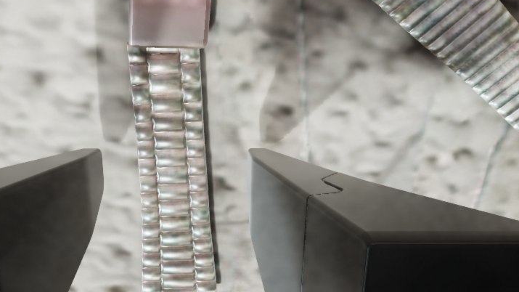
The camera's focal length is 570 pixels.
What's the planar correction from the current tool axis to the spot at column 101, row 230? -> Left by 20 millimetres / down by 25 millimetres
You're trying to reach the spot at column 235, row 224. Move left or right? -> Right
Figure out whether the spot at column 451, row 184 lies left or right of the hand. -> Right
